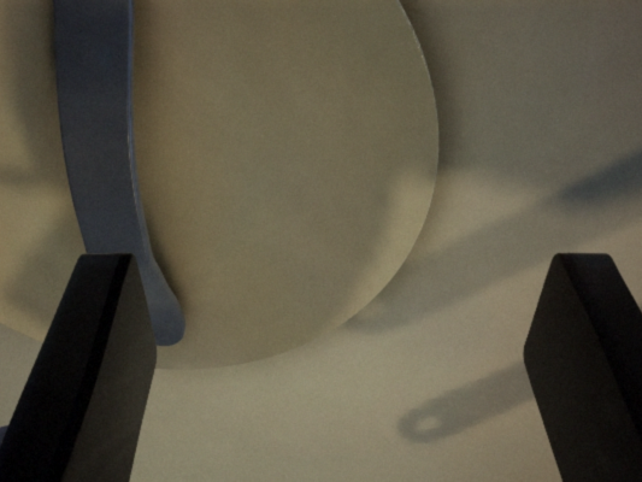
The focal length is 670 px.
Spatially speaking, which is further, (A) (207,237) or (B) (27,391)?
(A) (207,237)

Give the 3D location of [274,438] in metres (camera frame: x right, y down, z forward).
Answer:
(-0.024, 0.100, 0.339)

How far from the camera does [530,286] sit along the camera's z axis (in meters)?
0.264

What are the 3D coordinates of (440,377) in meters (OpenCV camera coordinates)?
(0.054, 0.061, 0.301)

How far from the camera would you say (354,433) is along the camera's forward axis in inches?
13.06

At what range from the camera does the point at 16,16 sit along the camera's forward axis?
190 mm

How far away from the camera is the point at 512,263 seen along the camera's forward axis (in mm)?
258

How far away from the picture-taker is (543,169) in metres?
0.231

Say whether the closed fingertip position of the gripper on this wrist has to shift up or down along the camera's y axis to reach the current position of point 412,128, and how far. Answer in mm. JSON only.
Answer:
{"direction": "up", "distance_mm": 42}

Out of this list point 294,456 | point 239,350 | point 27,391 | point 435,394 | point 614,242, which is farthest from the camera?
point 294,456

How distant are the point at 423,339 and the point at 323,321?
4.9cm

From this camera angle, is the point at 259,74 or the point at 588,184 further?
the point at 588,184

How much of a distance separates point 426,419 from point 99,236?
0.189 metres

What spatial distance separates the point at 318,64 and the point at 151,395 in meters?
0.199

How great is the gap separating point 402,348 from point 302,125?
0.123 m

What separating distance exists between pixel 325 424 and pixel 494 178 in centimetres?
15.8

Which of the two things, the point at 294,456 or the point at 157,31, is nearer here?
the point at 157,31

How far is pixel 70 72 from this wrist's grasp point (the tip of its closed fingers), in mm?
124

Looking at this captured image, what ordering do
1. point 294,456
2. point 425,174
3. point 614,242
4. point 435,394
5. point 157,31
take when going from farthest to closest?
1. point 294,456
2. point 435,394
3. point 614,242
4. point 425,174
5. point 157,31

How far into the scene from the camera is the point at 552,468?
0.337 metres

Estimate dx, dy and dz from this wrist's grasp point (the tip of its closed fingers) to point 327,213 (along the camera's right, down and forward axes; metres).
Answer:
(-0.001, -0.016, 0.136)

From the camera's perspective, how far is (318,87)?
20.3 cm

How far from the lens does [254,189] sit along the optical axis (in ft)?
0.743

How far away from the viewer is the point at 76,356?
0.072 m

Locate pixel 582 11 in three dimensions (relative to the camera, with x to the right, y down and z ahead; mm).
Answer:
(76, -67, 197)

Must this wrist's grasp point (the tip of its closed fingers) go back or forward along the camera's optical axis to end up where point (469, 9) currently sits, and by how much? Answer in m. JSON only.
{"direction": "forward", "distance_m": 0.102}

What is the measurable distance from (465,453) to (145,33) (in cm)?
25.1
